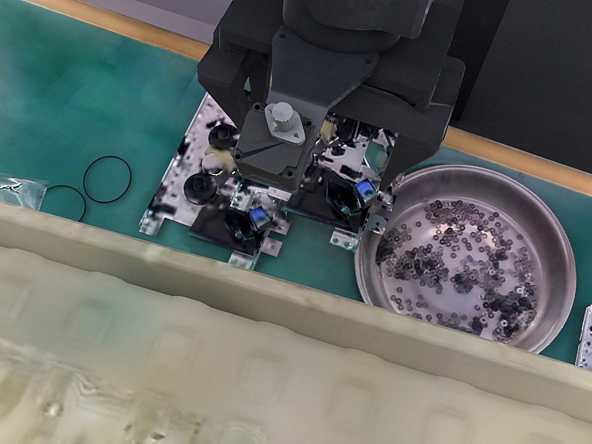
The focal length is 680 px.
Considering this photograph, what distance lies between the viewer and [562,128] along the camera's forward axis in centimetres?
104.1

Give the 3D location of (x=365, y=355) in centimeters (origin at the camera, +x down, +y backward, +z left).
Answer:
(4.7, -23.7, -2.4)

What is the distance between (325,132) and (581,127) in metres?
0.767

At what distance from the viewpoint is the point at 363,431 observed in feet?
0.750

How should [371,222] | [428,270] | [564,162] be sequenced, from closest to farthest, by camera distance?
[371,222]
[428,270]
[564,162]

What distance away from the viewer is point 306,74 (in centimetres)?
28.7

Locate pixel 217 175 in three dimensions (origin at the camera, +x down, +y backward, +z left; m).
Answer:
(-0.031, -0.447, 0.052)

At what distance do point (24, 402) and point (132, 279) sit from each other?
55mm

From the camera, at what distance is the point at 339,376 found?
236mm

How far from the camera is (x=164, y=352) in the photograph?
237 mm

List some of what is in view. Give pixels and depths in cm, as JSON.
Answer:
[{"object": "metal dish", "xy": [477, 184], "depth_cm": 43.8}, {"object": "small washers", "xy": [493, 293], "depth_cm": 41.8}]

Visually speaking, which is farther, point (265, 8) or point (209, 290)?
point (265, 8)

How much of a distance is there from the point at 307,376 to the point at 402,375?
33mm

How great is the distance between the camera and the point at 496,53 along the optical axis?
1.096 metres

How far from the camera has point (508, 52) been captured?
3.599 ft

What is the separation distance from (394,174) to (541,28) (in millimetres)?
886

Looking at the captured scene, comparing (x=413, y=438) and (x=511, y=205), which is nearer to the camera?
(x=413, y=438)

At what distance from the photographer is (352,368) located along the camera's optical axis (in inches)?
9.35
